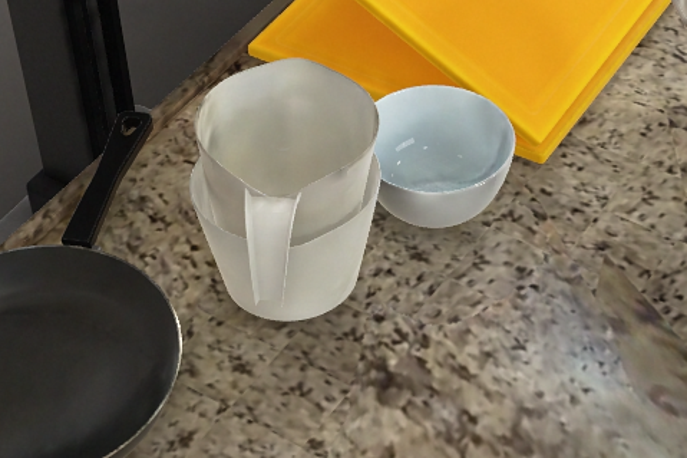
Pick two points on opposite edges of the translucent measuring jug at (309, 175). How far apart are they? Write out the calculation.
True span ≈ 12.3 cm
Edges: (209, 201), (371, 160)
Span in pixels = √((371 − 209)² + (201 − 160)²) = 167 px
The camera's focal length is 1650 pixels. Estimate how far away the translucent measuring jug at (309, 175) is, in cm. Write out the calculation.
Depth = focal length × true span ÷ span in pixels = 1650 × 12.3 ÷ 167 = 121.5 cm
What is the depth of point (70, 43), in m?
2.15
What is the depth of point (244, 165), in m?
1.28
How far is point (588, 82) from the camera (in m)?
1.42
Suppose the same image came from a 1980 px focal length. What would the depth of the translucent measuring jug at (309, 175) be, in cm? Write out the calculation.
Depth = focal length × true span ÷ span in pixels = 1980 × 12.3 ÷ 167 = 145.8 cm
